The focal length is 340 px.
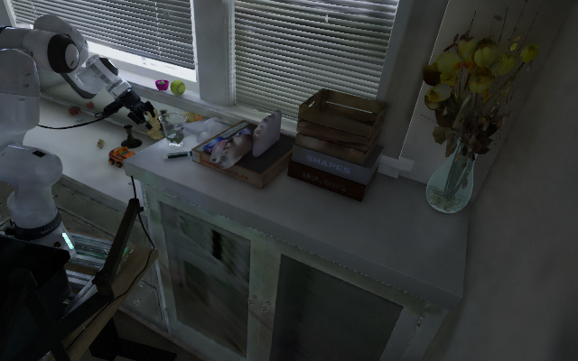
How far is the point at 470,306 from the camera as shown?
76.7 cm

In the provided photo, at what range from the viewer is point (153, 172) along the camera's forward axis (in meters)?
1.134

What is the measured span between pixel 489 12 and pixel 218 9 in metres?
0.867

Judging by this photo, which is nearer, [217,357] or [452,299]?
[452,299]

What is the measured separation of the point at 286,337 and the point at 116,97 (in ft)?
3.917

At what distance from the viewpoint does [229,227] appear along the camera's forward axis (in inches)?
45.03

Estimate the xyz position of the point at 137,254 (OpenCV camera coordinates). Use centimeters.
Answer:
(-53.3, 26.2, 121.4)

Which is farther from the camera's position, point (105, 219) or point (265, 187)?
point (105, 219)

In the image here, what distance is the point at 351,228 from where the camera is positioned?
99.1 cm

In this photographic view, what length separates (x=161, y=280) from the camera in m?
1.539

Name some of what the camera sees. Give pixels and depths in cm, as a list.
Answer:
- clear plastic cup (176, 128): 122.3 cm
- wooden crate (322, 122): 104.2 cm
- brown box (316, 174): 112.8 cm
- grey box (363, 172): 105.4 cm

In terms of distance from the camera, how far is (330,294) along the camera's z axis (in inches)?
43.04

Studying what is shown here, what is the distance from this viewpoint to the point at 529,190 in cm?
65.6

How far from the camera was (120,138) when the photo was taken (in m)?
1.718

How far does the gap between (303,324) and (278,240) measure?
379 millimetres

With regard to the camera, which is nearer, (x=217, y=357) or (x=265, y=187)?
(x=265, y=187)

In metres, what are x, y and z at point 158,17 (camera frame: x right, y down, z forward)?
(-0.528, -0.660, 1.395)

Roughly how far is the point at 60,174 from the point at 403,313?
104.4 cm
